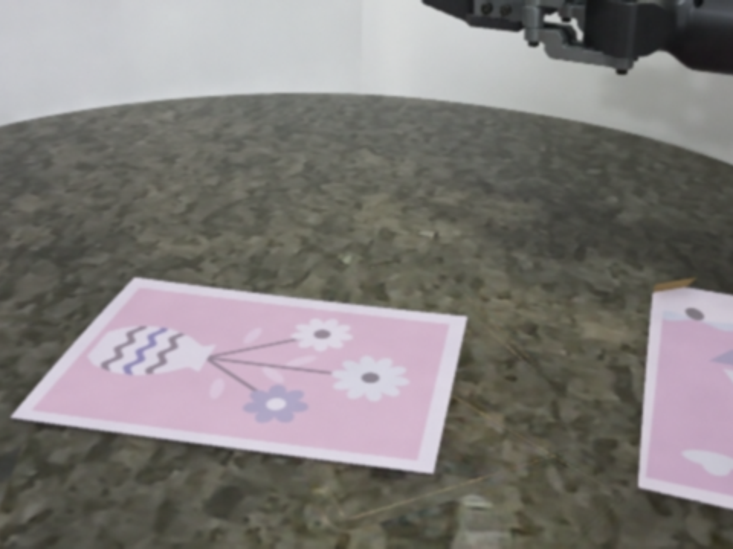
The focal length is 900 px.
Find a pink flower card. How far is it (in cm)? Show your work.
Position in the image: (272, 362)
Edge pixels: (69, 347), (450, 395)
Size in pixels = √((450 − 69)² + (395 − 347)²) = 384 px
Physical size ≈ 18.8 cm
Depth = focal length × physical size ÷ size in pixels = 900 × 18.8 ÷ 384 = 44.1 cm
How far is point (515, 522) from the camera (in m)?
0.359
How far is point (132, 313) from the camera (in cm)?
47.1
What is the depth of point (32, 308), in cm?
47.4
